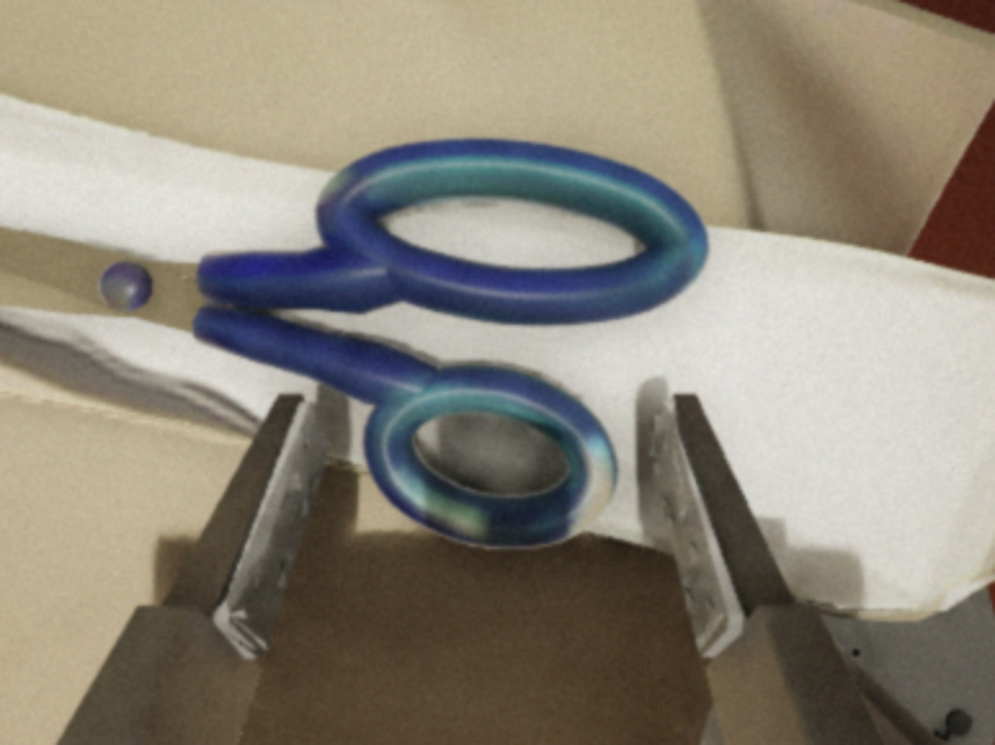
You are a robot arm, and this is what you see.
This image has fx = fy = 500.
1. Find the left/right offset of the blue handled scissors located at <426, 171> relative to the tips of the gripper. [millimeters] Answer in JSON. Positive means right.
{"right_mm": -12}
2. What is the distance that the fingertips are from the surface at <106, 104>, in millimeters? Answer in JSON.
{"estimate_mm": 121}
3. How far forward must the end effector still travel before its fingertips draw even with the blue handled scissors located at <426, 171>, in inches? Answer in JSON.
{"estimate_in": 1.4}
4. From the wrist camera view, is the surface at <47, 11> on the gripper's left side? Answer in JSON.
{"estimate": true}
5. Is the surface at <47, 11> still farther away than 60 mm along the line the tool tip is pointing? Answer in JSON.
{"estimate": true}
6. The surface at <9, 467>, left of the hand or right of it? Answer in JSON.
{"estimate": "left"}
